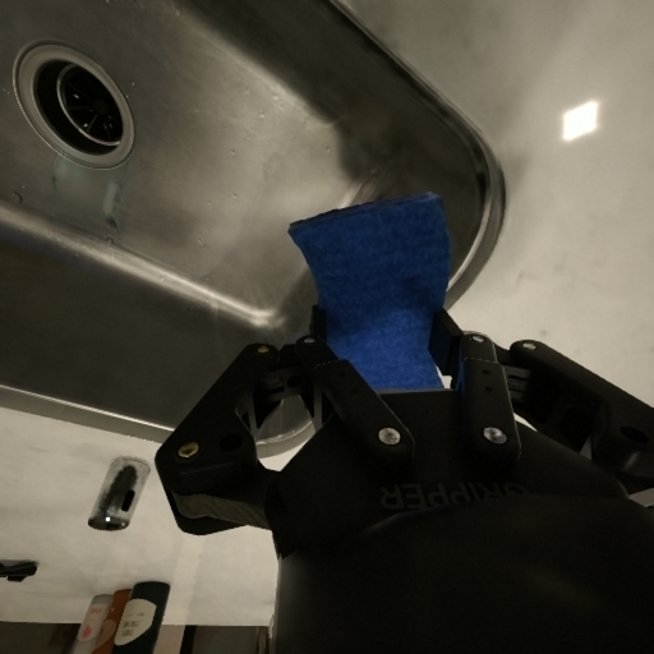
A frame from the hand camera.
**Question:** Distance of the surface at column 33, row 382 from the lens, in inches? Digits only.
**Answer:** 12.8

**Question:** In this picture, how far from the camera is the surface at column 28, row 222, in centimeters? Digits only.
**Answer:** 41.3

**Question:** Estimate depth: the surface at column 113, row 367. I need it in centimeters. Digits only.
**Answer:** 37.9

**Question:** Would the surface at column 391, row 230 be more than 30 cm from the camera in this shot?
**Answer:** No

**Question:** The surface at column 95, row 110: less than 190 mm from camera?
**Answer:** No

